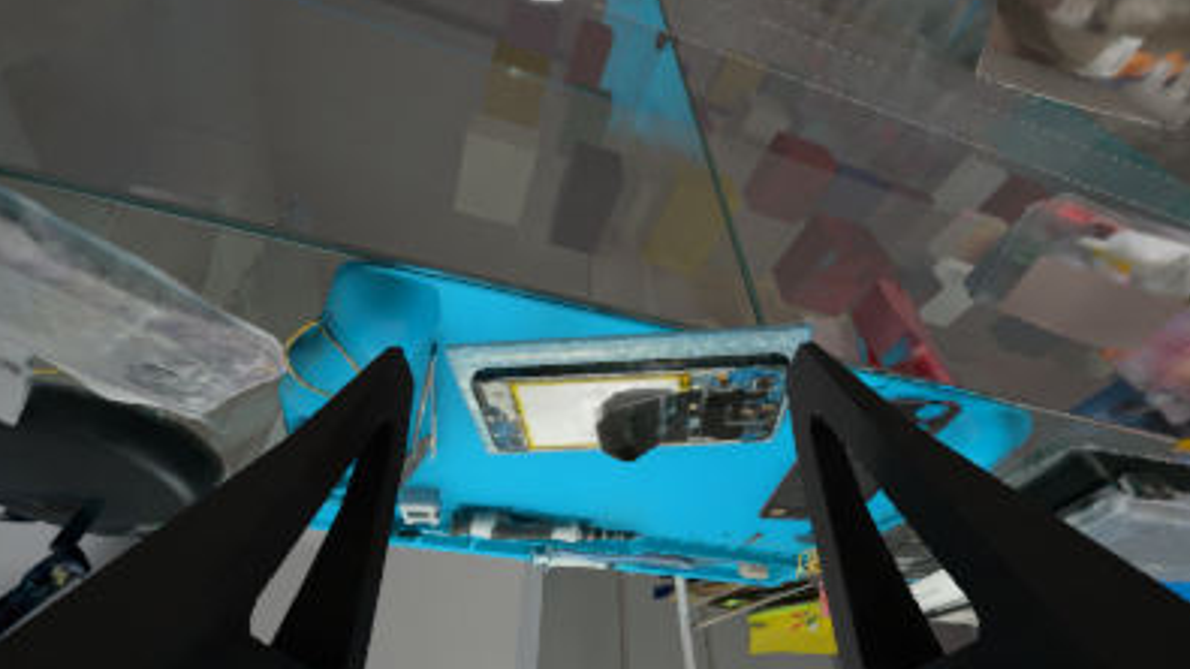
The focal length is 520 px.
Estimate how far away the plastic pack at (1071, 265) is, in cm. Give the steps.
Actual span ~ 20.0 cm
Opposite edges: (997, 241), (1186, 302)
Apparent span = sqrt((1186 - 997)**2 + (302 - 241)**2) = 199 px
Distance from the camera = focal length * actual span / apparent span = 520 * 20.0 / 199 = 52.3 cm
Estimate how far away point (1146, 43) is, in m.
1.19
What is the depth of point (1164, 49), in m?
1.20
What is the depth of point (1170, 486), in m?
0.32
